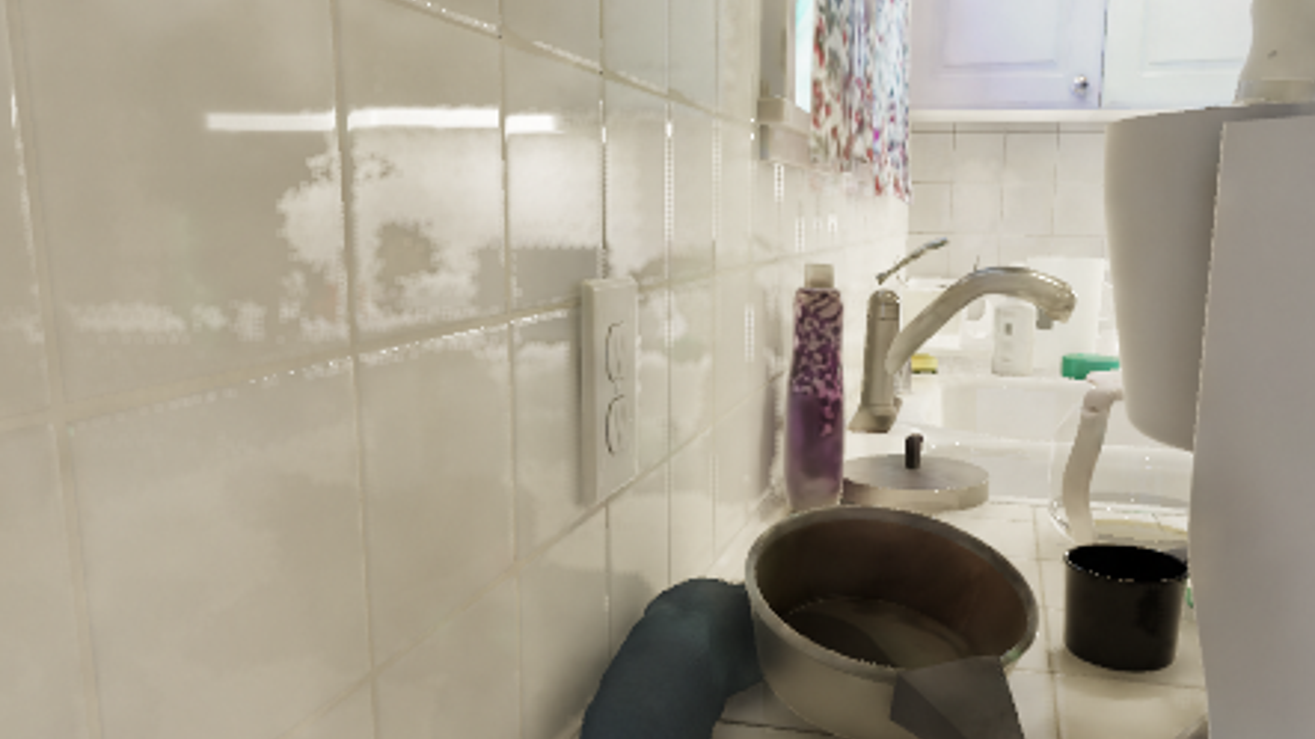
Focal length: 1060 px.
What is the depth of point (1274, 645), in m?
0.25
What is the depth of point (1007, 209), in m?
2.36
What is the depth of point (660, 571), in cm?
67.7
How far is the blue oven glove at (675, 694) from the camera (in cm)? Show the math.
True size ≈ 6.4 cm
Opposite edges: (617, 651), (715, 725)
Size in pixels = √((715 − 617)² + (725 − 651)²) = 123 px
Depth = focal length × true size / size in pixels = 1060 × 6.4 / 123 = 55.2 cm
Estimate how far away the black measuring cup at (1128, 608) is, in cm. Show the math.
True size ≈ 7.1 cm
Opposite edges: (1063, 608), (1183, 608)
Size in pixels = 1183 − 1063 = 120 px
Depth = focal length × true size / size in pixels = 1060 × 7.1 / 120 = 62.7 cm
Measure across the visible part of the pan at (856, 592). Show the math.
True size ≈ 14.5 cm
Opposite edges: (748, 589), (1018, 663)
Size in pixels = √((1018 − 748)² + (663 − 589)²) = 280 px
